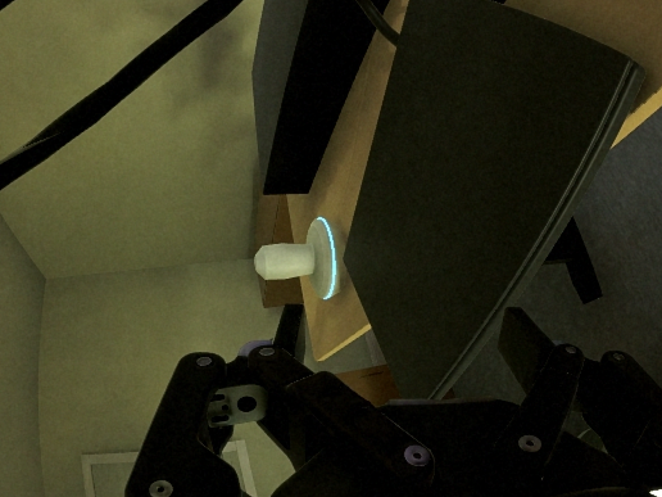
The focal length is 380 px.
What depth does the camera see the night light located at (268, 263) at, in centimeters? 53.6
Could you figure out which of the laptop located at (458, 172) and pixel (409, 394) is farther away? pixel (409, 394)
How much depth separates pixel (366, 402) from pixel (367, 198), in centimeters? 32.7
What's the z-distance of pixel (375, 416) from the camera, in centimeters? 7.4
